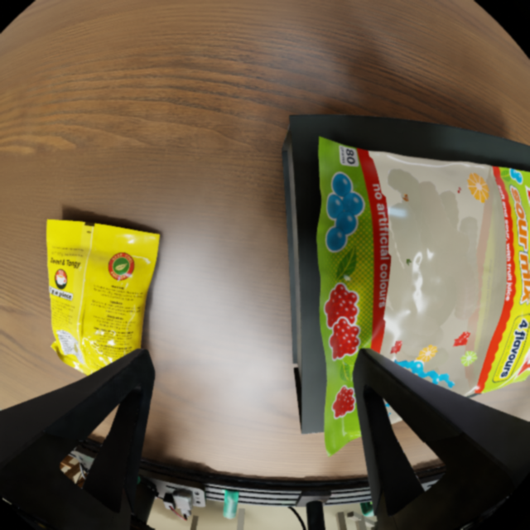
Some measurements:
In tool coordinates, the vertical delta from the gripper's pointing axis to the point at x=105, y=89 is 14.3cm up.
Aligning the claw with the point at x=138, y=187 in the gripper frame takes 9.3cm left and 5.1cm up.
In the photo, the yellow snack bag near x=110, y=281 is found to the left of the gripper.
Counting only the direction the gripper points, the yellow snack bag near x=110, y=281 is ahead of the jaw tips by 9.7cm.
The camera is separated from the point at x=105, y=89 by 16.9cm.
Along the gripper's pointing direction, the point at x=92, y=14 lies ahead of the fingertips by 16.4cm.
The z-distance from the camera to the point at x=138, y=187 is 19.2cm.
